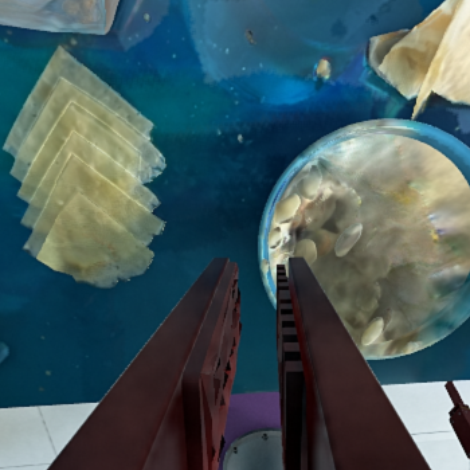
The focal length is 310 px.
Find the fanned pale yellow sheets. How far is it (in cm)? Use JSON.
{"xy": [93, 255], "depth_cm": 20.9}
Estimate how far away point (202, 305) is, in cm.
5.0
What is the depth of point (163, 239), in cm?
20.7
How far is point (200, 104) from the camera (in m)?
0.185
